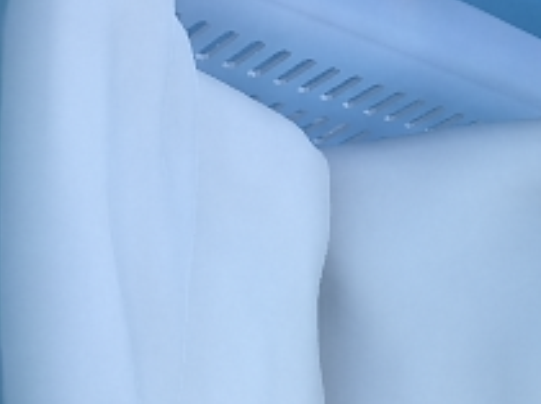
So how far away from us is the surface at [209, 220] in this picture? -> ~20.2 cm.
depth check: the surface at [410, 338] beyond the surface at [222, 142]? Write 1 for yes and 0 for no. -> 1
I need to know: is the surface at [377, 45] nearer the camera than the surface at [21, 297] is? Write 1 for yes and 0 for no. -> 0
I want to know how far the surface at [24, 104] is from the camera. -> ~12.5 cm.
Measure the surface at [410, 338] to the surface at [377, 45], straight line. -> ~6.2 cm.
Distance of the surface at [227, 114] from the lens? -> ~20.2 cm.
What's the straight distance from the surface at [21, 297] over to the surface at [24, 104]? -> ~2.2 cm.
